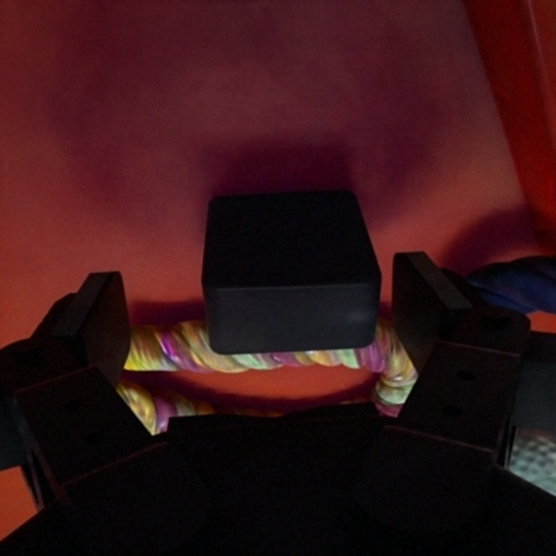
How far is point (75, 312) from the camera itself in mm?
123

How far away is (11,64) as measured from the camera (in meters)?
0.144

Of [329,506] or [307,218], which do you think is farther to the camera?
[307,218]

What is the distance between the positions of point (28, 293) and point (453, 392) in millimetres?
148

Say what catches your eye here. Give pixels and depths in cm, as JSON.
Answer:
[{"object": "black box", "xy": [288, 274], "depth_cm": 13.8}]

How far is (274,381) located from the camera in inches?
8.57

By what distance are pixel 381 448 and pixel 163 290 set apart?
0.438 ft

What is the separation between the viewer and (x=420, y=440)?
6.6 centimetres

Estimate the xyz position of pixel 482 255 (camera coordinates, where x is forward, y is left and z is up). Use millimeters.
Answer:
(188, -65, 7)

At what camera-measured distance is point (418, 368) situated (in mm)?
135

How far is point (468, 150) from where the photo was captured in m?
0.165

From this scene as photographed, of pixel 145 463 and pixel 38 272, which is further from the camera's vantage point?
pixel 38 272

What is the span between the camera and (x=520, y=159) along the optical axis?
0.165m

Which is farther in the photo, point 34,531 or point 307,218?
point 307,218

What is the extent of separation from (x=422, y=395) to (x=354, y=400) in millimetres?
147

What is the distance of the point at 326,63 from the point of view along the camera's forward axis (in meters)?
0.148

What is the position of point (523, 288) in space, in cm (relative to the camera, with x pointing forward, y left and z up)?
(16.1, -6.6, -0.3)

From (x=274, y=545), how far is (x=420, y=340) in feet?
0.249
